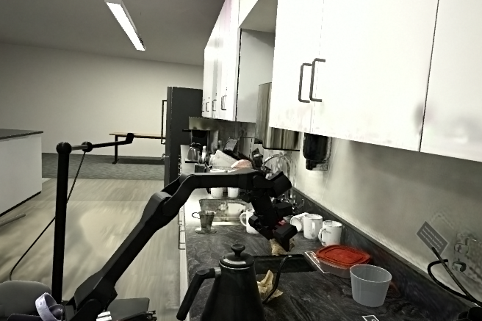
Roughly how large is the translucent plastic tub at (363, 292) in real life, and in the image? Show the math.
True size ≈ 10.0 cm
Edge pixels: (351, 279), (387, 291)
Apparent size = √((387 - 351)² + (291 - 279)²) = 38 px
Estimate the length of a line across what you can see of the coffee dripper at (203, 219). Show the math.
True size ≈ 10.2 cm
Edge pixels: (203, 210), (205, 234)
Apparent size = √((205 - 203)² + (234 - 210)²) = 24 px
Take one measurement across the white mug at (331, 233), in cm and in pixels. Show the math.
True size ≈ 9.0 cm
Edge pixels: (318, 232), (340, 235)
Apparent size = √((340 - 318)² + (235 - 232)²) = 22 px
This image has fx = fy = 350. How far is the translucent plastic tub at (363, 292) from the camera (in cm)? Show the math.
Depth = focal length × true size / apparent size = 350 × 10.0 / 38 = 92.1 cm
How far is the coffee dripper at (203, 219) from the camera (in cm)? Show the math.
Depth = focal length × true size / apparent size = 350 × 10.2 / 24 = 148.7 cm
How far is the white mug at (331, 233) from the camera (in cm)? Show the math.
Depth = focal length × true size / apparent size = 350 × 9.0 / 22 = 143.2 cm
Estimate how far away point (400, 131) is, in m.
0.553
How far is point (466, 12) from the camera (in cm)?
43.5
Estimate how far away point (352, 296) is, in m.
1.006
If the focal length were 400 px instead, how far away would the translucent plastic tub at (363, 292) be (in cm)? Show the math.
Depth = focal length × true size / apparent size = 400 × 10.0 / 38 = 105.3 cm
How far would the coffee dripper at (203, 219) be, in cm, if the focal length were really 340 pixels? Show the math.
Depth = focal length × true size / apparent size = 340 × 10.2 / 24 = 144.5 cm
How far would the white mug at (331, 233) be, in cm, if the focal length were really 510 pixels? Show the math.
Depth = focal length × true size / apparent size = 510 × 9.0 / 22 = 208.6 cm
